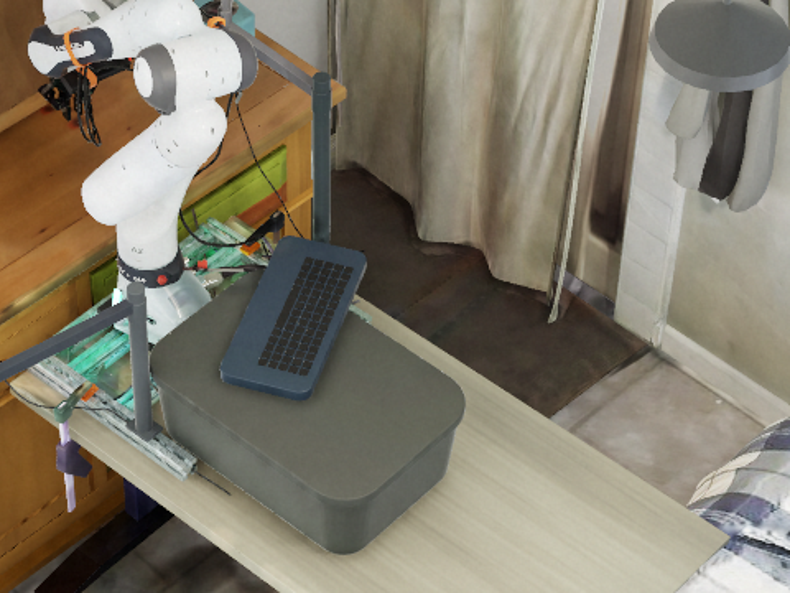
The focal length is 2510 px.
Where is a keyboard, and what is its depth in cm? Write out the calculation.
Position in the image: (288, 353)
Endpoints: (252, 299), (337, 336)
Size in pixels = sqrt((337 - 252)^2 + (336 - 299)^2) = 93 px
Actual size: about 17.5 cm
Distance = focal length * actual size / size in pixels = 2510 * 17.5 / 93 = 472.3 cm
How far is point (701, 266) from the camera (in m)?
5.50
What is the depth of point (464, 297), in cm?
587.6
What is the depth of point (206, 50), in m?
4.23
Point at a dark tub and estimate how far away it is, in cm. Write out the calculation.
Position in the image: (415, 412)
Endpoints: (242, 490), (365, 319)
Size in pixels = sqrt((365 - 242)^2 + (490 - 319)^2) = 211 px
Actual size: about 38.0 cm
Distance = focal length * actual size / size in pixels = 2510 * 38.0 / 211 = 452.0 cm
